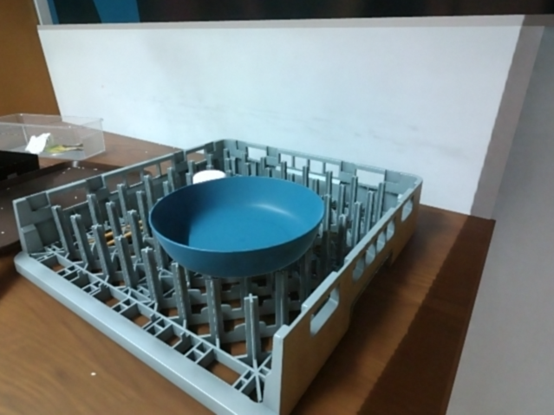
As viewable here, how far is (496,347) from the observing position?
78.5cm

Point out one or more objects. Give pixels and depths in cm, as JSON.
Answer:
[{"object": "blue plate", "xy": [191, 217], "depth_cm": 47.7}, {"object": "grey dishwasher rack", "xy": [303, 344], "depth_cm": 32.8}]

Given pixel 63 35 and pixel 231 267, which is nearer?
pixel 231 267

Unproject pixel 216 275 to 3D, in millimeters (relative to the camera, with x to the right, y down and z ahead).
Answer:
(-60, 67, 356)

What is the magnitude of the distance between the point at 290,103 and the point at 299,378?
2.203 feet

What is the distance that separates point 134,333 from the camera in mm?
411

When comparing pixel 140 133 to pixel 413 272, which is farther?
pixel 140 133

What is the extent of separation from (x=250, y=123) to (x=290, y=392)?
0.750 m

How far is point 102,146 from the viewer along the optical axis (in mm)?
1108

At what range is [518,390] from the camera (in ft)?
2.597

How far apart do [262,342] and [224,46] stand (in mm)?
767

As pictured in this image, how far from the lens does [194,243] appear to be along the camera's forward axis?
0.436 m

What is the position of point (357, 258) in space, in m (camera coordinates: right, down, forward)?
(0.093, 0.059, 0.403)

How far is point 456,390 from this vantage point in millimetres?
888

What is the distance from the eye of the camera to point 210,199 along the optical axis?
0.499m

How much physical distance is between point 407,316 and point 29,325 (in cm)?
47.5

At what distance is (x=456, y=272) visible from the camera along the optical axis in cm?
53.5

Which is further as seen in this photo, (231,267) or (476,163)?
(476,163)
